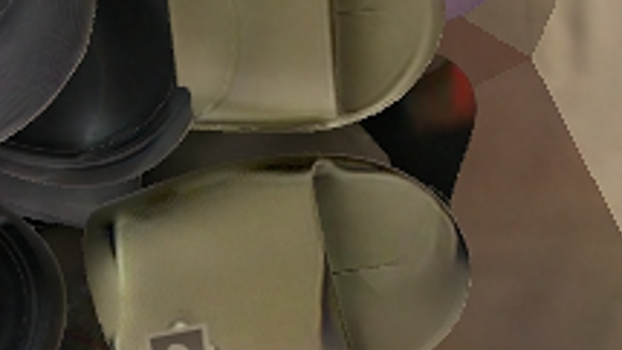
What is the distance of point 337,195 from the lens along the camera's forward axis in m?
0.239

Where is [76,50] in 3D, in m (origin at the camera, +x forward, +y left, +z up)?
(0.130, 0.050, 0.026)

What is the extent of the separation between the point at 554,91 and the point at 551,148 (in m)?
0.133

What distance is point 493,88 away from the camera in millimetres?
1367

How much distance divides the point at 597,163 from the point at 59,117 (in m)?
1.330

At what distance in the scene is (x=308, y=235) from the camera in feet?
0.718

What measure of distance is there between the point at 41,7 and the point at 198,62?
0.290ft

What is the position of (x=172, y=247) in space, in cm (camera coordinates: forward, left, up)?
(21.3, 5.0, -2.6)

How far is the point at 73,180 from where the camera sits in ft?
0.667

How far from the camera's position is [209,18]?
20.1 cm

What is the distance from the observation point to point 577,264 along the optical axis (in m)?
1.272

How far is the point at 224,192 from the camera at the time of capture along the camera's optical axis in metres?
0.219

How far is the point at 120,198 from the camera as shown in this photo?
232 millimetres

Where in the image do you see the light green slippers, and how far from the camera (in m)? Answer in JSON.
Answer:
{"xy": [137, 276], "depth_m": 0.211}
